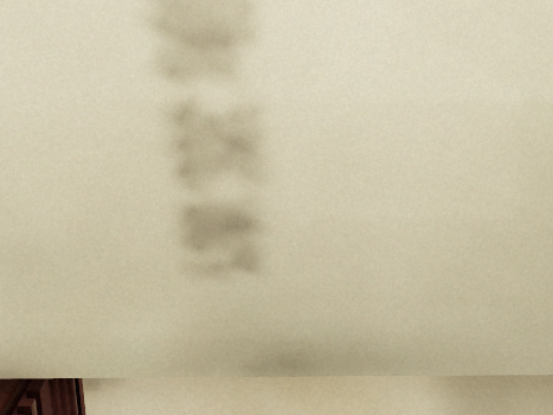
Input: distance from camera to pixel column 433, row 178?
A. 7 inches
B. 4 inches
C. 3 inches
D. 12 inches
Output: B.
Input: Could you work out the distance between pixel column 280, row 55 and pixel column 132, row 376?
A. 2 inches
B. 4 inches
Output: A.
Input: Kindly provide the distance between pixel column 60, row 31 and pixel column 195, row 339.
A. 4 inches
B. 2 inches
Output: B.
Input: Depth estimate for pixel column 109, row 205, please.
A. 7 inches
B. 5 inches
Output: B.
